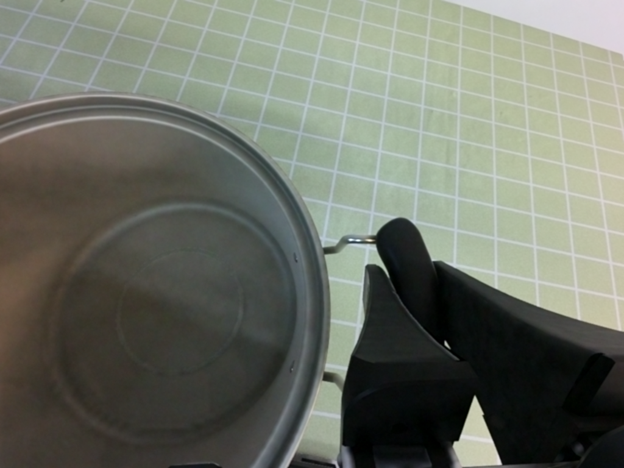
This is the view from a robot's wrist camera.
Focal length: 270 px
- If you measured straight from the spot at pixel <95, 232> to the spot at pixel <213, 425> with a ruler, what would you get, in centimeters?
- 19.3cm or so.
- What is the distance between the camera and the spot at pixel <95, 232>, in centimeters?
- Looks like 23.6cm.
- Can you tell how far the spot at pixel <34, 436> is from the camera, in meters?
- About 0.168m.
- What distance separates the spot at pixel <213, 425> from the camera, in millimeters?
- Its depth is about 211mm.
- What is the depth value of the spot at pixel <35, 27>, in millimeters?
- 304mm.
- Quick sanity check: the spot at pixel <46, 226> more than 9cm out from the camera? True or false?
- true
